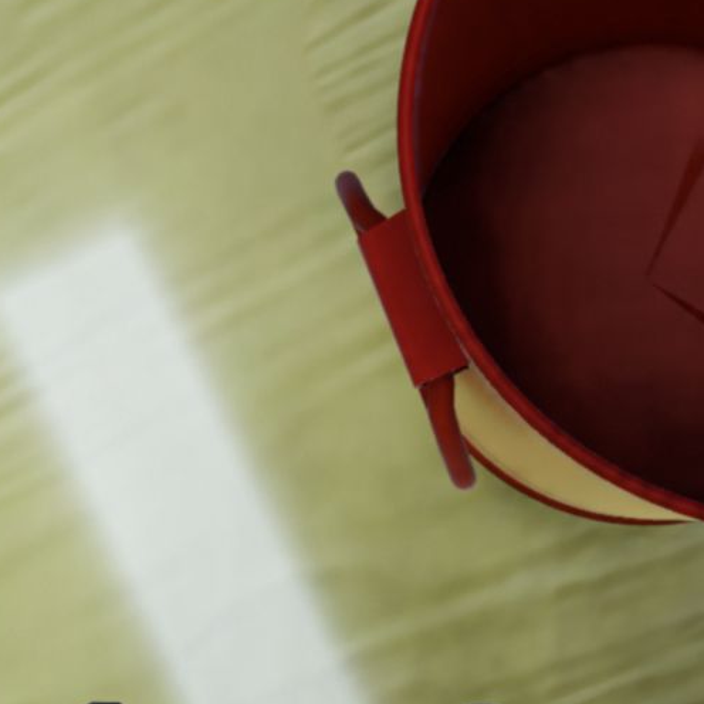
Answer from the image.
Depth estimate for pixel [173, 145], please. I need it in centimetres. No need to be exact. Tell me briefly.
=> Roughly 29 cm.
What's the range from the camera to pixel [582, 207]? I need it in centimetres. No need to be exact. Answer in a sentence.
=> The camera is 28 cm from pixel [582, 207].
Determine whether pixel [300, 629] is located at a distance greater than 38 cm from the camera. Return a boolean.
=> False
Can you tell how far pixel [17, 484] is from the camera? I need it in centimetres. No need to be exact. Tell me briefly.
=> Roughly 28 cm.
Depth estimate for pixel [202, 224], please. I need it in centimetres. No need to be exact. Tell me briefly.
=> Roughly 28 cm.
In three-dimensional space, how far apart are pixel [426, 215] and pixel [17, 484]? I need it in centimetres. No need to be exact. Tell me briefly.
=> Looks like 10 cm.
